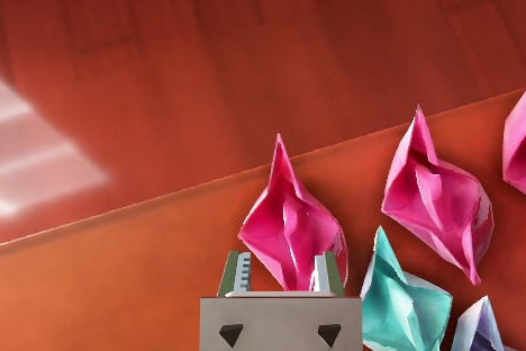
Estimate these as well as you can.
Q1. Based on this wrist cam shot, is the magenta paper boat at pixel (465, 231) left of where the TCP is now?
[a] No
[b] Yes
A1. a

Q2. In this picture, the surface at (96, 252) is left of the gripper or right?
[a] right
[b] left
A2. b

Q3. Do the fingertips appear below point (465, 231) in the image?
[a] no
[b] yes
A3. b

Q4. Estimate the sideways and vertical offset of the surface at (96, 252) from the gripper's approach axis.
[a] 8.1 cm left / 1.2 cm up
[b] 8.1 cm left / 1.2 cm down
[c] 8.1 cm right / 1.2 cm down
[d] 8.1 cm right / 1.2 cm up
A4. b

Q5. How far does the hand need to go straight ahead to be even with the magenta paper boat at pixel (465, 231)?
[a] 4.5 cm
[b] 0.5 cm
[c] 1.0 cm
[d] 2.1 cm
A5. a

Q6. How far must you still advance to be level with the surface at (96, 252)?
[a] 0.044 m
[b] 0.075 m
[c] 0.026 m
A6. a

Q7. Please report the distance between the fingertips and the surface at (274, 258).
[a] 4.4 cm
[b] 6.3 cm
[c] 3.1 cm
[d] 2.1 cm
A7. a

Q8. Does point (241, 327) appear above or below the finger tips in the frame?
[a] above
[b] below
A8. b

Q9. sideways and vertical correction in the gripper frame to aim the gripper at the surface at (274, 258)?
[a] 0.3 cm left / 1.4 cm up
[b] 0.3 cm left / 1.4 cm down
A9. b

